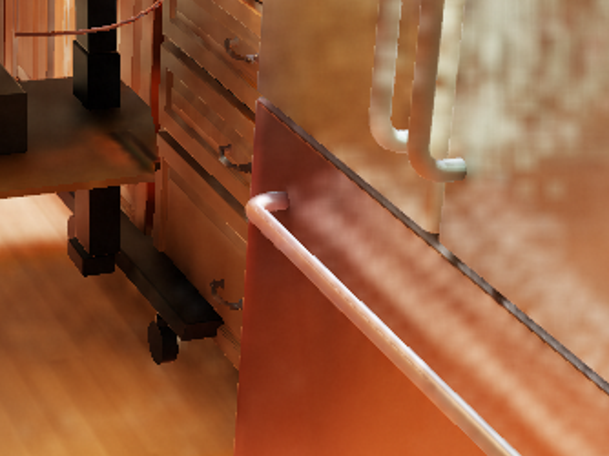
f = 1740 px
(1) What is the distance between the camera and the point at [26, 292]?
Solution: Seen from the camera, the point at [26, 292] lies at a depth of 3.19 m.
(2) The point at [134, 449] — depth?
Solution: The point at [134, 449] appears at a camera distance of 2.72 m.
(3) How far does the point at [593, 279] lie from the point of view of this shot?
Solution: The camera sees the point at [593, 279] at a depth of 1.49 m.
(4) In three-dimensional space, how far apart are the point at [593, 279] and the point at [447, 35]?
Solution: Going straight from the point at [593, 279] to the point at [447, 35] covers 0.31 m.
(5) which one is more distant the point at [447, 35] or the point at [177, 106]
Solution: Ranking the point at [447, 35] and the point at [177, 106] by depth, the farther comes out as the point at [177, 106].
(6) distance the point at [26, 292] and the point at [134, 449]
Solution: Measured in 3D, the distance from the point at [26, 292] to the point at [134, 449] is 0.57 m.
(7) Quick one: the point at [247, 404] or the point at [464, 196], which is farther out from the camera?
Solution: Of the point at [464, 196] and the point at [247, 404], the more distant from the viewpoint is the point at [247, 404].
(8) What is the distance between the point at [247, 404] and the point at [464, 196], measured point to point?
Solution: Going straight from the point at [247, 404] to the point at [464, 196] covers 0.67 m.
